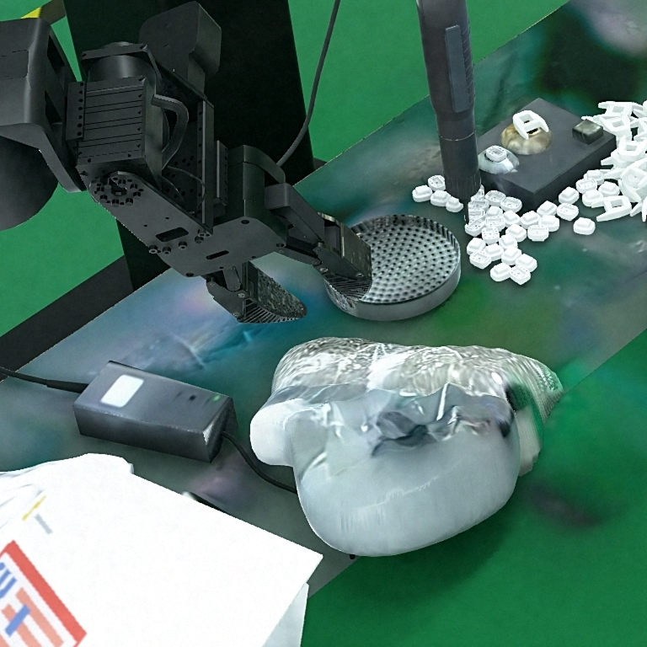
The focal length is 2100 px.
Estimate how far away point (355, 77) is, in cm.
323.0
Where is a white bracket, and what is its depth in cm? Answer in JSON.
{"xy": [638, 145], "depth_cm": 173.2}
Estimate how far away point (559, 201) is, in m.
1.731
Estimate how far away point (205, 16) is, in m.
1.359
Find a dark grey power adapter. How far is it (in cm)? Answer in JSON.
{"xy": [187, 421], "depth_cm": 154.1}
